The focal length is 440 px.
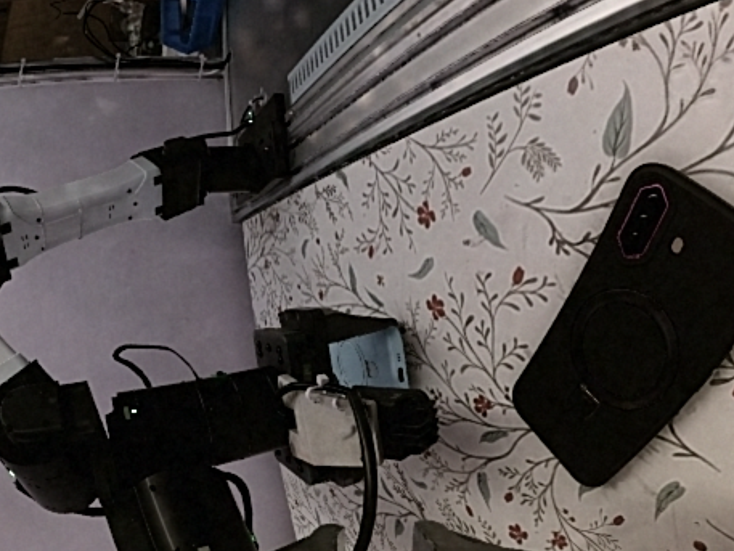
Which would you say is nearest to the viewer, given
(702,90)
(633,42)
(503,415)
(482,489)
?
(702,90)

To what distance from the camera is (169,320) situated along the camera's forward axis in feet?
2.298

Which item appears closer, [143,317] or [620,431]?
[620,431]

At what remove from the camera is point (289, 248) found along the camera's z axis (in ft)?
1.710

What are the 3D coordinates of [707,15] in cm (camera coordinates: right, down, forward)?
(13.6, -9.8, 11.3)

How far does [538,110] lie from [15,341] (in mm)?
786

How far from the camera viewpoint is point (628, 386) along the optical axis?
16.5cm

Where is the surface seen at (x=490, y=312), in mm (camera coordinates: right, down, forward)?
(73, 23, 253)

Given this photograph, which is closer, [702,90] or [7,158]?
[702,90]

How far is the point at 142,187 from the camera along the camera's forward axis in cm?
42.4

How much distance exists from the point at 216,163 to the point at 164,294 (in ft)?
1.006

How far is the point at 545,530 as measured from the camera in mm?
226

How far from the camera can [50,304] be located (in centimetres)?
59.3

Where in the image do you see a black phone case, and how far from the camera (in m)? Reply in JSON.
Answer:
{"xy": [606, 412], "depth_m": 0.176}

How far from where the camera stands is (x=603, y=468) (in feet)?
0.583

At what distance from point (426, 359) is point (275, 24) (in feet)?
1.477

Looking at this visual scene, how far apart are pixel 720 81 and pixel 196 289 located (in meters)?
0.756

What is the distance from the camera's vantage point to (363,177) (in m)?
0.354
